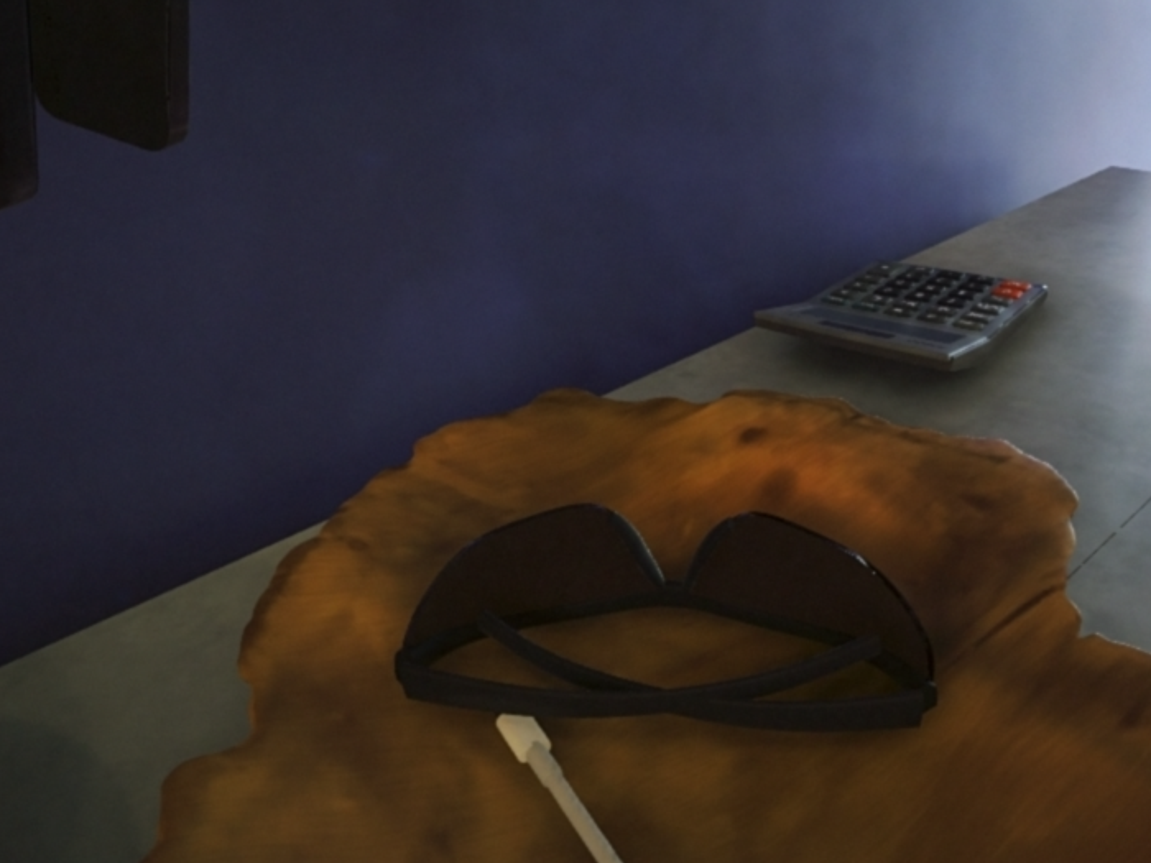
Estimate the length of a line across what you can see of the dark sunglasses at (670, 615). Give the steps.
True size ≈ 12.9 cm
Opposite edges: (421, 601), (925, 630)
Apparent size = √((925 - 421)² + (630 - 601)²) = 505 px
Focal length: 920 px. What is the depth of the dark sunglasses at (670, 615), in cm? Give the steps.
Depth = focal length × true size / apparent size = 920 × 12.9 / 505 = 23.5 cm
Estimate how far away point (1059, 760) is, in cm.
20.3
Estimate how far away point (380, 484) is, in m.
0.29
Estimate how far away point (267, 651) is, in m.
0.23
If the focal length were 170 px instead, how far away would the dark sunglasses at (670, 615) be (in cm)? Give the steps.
Depth = focal length × true size / apparent size = 170 × 12.9 / 505 = 4.3 cm
